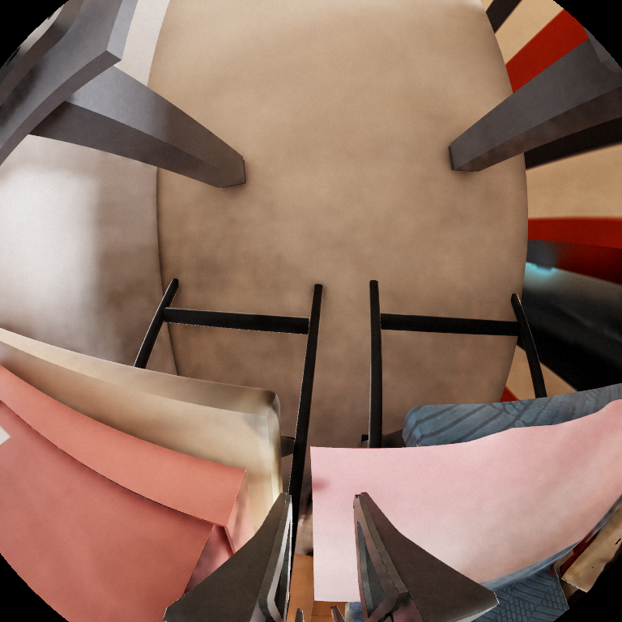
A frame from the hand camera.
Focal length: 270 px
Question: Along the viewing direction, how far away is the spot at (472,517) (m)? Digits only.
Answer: 0.116

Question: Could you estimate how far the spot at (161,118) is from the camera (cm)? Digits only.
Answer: 20.3

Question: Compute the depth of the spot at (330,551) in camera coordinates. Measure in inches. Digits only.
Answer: 5.4

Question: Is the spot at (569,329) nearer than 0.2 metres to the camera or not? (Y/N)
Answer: N.

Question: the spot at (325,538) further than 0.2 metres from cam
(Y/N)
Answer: N.

